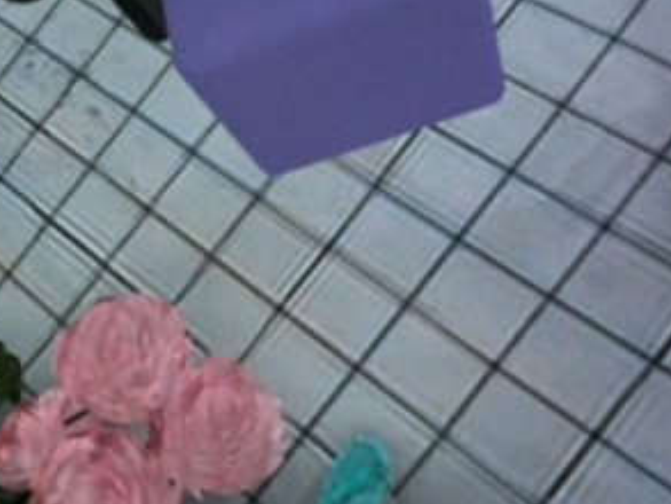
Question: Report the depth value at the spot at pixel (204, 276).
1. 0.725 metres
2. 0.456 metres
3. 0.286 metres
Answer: 2

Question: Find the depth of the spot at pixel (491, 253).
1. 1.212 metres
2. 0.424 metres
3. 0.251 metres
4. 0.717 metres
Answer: 2

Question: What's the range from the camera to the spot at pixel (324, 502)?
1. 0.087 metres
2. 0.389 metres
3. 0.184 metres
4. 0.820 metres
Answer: 2

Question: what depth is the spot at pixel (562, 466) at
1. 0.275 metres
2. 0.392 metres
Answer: 2

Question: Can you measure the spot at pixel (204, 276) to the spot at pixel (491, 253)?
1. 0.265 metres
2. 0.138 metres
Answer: 2

